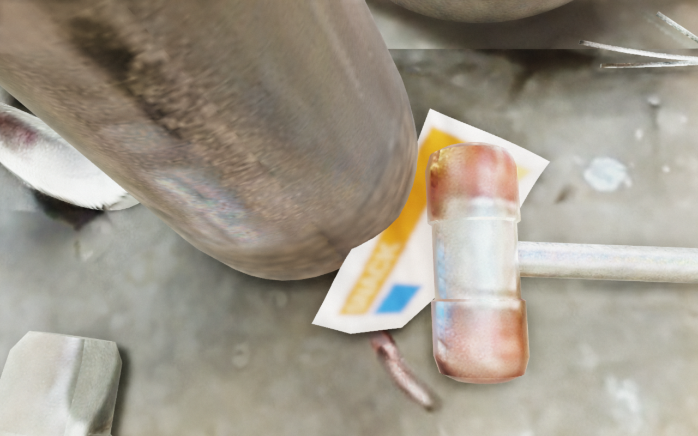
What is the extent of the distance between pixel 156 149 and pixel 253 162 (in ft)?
0.077

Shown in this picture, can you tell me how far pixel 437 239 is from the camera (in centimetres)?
22.1

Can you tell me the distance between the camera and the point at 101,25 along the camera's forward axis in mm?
92

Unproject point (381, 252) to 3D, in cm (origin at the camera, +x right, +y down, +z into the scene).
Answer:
(1.2, 1.3, 23.2)

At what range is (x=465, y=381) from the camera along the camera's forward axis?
0.698 feet

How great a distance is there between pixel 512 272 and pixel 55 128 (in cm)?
15.2

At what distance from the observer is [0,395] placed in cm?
21.9

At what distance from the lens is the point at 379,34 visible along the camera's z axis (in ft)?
0.594

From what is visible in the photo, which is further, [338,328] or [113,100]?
[338,328]

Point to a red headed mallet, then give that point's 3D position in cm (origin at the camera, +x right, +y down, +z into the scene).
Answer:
(494, 325), at (5.0, 3.7, 20.6)

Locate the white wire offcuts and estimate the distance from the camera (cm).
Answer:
[619,49], 26.1 cm

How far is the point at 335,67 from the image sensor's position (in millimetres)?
141

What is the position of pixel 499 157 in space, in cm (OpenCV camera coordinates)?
(5.4, -2.2, 21.6)

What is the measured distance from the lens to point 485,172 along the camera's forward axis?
0.213 m

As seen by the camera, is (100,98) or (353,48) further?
(353,48)

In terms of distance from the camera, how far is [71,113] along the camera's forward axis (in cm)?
11.5

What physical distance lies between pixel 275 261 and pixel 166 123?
3.75 inches

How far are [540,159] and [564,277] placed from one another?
0.172 feet

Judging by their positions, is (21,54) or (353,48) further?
(353,48)
